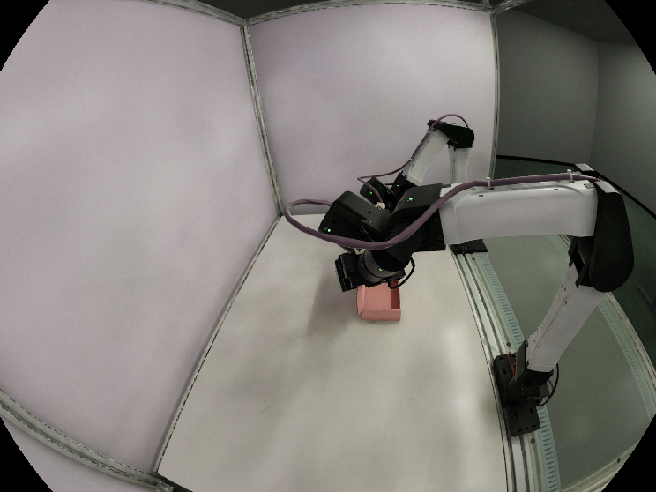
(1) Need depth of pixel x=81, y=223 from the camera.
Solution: 29.3cm
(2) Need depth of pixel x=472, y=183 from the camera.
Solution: 23.2cm
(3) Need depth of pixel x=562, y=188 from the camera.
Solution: 17.4cm
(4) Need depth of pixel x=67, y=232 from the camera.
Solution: 26.3cm
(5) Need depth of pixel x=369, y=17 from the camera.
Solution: 70.2cm
